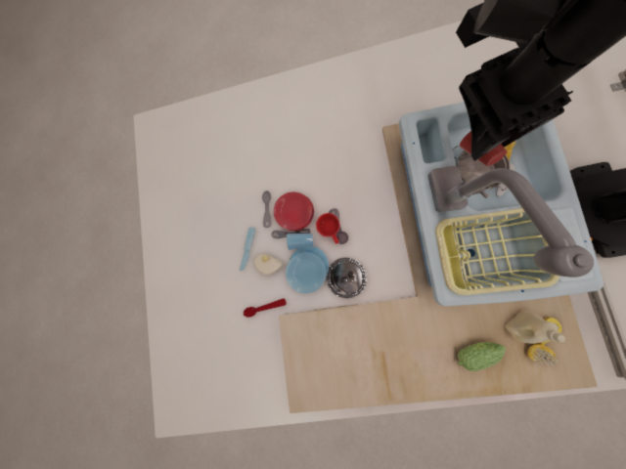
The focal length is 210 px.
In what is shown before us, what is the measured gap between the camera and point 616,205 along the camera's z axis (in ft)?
1.313

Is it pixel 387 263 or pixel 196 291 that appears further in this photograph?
pixel 196 291

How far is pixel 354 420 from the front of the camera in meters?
1.126

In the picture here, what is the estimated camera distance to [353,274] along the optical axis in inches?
19.48

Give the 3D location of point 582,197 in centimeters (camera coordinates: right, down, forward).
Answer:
(57.1, -7.8, 43.9)

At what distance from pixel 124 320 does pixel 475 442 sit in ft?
7.037

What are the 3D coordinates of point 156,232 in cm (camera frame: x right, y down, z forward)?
(-44.1, -0.7, 58.5)

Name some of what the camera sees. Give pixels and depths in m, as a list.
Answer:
- blue plate (305, 277): 0.507 m
- cream detergent bottle (528, 331): 0.399 m
- silver pot lid (351, 272): 0.496 m
- grey faucet (442, 187): 0.390 m
- yellow dish rack (454, 276): 0.406 m
- red plate (290, 206): 0.536 m

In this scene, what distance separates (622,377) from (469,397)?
29.6cm

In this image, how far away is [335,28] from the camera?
142.4cm

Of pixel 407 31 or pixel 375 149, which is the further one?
pixel 407 31

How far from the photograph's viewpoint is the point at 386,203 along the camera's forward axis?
1.683 feet

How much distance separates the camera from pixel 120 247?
1.437 metres

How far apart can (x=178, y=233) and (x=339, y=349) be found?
0.522 metres

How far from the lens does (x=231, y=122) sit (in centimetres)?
59.6

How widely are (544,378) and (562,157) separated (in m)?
0.437

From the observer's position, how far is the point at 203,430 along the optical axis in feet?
1.657

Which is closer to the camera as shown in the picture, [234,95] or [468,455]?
[234,95]
